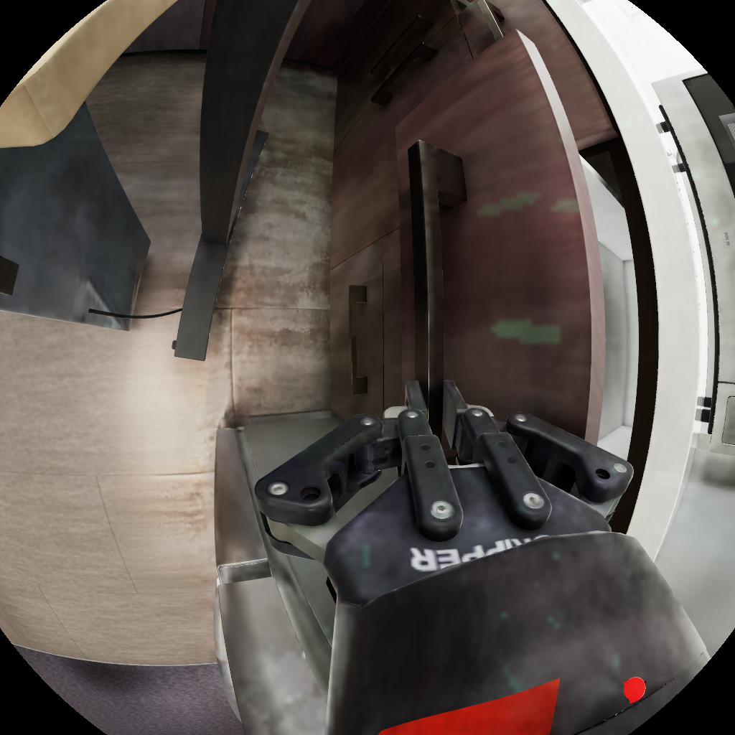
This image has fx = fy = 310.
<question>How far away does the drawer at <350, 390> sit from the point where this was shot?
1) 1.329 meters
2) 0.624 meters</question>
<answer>2</answer>
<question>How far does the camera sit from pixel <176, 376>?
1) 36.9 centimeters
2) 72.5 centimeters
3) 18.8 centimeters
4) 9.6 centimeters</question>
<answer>2</answer>
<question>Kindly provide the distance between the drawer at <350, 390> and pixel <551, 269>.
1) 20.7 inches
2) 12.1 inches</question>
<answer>1</answer>
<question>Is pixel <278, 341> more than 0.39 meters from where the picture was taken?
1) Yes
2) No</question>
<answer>1</answer>
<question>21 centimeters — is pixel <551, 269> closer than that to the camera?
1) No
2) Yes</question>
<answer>2</answer>
